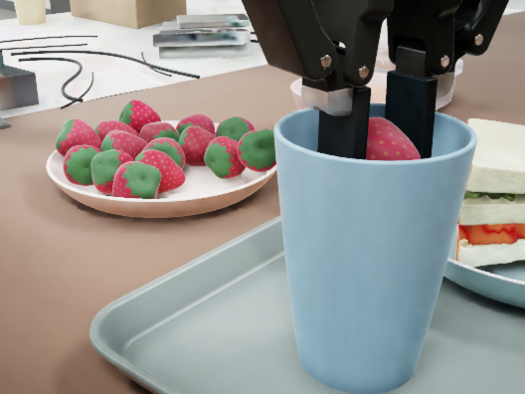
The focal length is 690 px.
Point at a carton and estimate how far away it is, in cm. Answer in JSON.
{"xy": [97, 0], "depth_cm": 134.6}
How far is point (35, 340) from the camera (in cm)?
35.3
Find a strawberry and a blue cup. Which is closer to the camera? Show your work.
Strawberry: pixel (229, 165), depth ≈ 52.7 cm
Blue cup: pixel (356, 314), depth ≈ 28.2 cm
Depths: 28.2 < 52.7
Closer: blue cup
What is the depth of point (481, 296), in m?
0.378
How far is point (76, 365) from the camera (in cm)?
33.3
